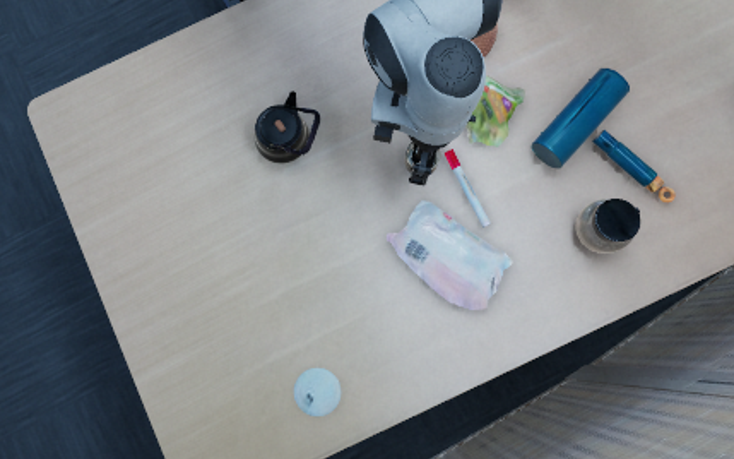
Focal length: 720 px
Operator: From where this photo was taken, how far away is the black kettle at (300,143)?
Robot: That's 4.0 ft.
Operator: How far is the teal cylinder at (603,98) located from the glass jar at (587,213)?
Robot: It's about 0.6 ft.
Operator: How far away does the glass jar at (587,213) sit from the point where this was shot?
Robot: 3.9 ft or so.
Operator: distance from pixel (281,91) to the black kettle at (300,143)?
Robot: I get 0.4 ft.
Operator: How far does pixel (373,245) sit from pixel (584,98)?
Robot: Around 1.4 ft.
